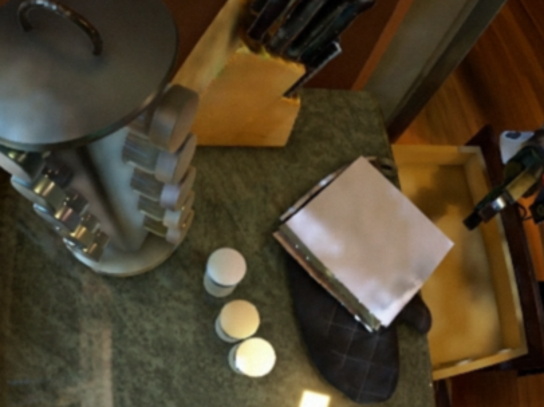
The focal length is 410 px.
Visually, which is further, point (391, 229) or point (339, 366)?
point (391, 229)

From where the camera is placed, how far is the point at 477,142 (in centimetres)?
86.3

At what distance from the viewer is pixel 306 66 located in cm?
46.4

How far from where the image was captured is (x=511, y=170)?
621 mm

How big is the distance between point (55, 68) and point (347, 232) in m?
0.423

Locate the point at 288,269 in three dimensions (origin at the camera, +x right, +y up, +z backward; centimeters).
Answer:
(2.2, -8.8, -54.4)

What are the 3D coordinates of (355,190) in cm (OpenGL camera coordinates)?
(11.9, 1.7, -58.1)

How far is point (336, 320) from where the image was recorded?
1.701 feet

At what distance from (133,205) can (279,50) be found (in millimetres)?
226

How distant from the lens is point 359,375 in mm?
494

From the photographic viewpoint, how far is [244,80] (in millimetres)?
462

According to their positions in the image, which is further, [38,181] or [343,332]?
[343,332]

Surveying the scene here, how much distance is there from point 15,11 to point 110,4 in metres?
0.077

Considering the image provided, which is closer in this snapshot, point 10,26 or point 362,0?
point 10,26

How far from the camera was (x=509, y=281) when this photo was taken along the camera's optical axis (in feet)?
2.372

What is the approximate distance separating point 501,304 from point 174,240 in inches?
26.16

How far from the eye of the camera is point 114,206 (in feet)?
1.182
